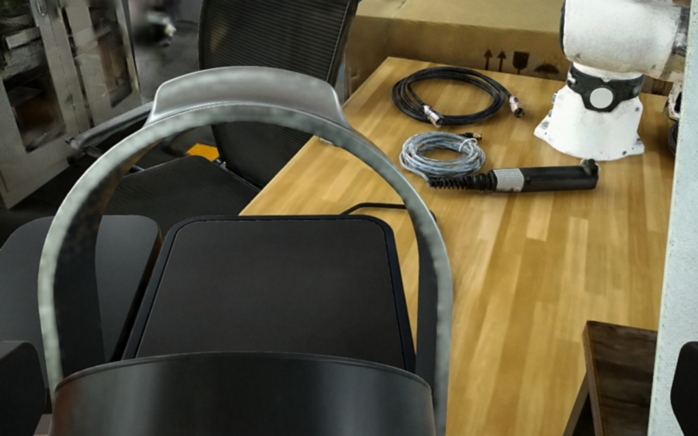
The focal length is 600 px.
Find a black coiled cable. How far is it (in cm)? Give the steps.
Location: (518, 110)
Endpoints: (392, 100), (508, 91)
Span in the image = √((508 − 392)² + (100 − 91)²) = 116 px
Physical span ≈ 24.6 cm
Distance = focal length × physical span / span in the image = 600 × 24.6 / 116 = 127.2 cm
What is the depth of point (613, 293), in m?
0.747
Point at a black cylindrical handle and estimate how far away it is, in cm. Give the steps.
Location: (589, 173)
Endpoints: (426, 182), (598, 173)
Span in the image = √((598 − 426)² + (182 − 173)²) = 172 px
Physical span ≈ 26.7 cm
Distance = focal length × physical span / span in the image = 600 × 26.7 / 172 = 93.1 cm
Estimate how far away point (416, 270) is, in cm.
77.7
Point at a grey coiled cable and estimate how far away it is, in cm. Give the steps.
Location: (437, 166)
Endpoints: (403, 155), (485, 155)
Span in the image = 485 − 403 = 82 px
Physical span ≈ 13.9 cm
Distance = focal length × physical span / span in the image = 600 × 13.9 / 82 = 101.7 cm
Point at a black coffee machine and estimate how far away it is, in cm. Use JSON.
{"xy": [336, 321], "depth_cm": 26.2}
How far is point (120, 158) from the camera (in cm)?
16.1
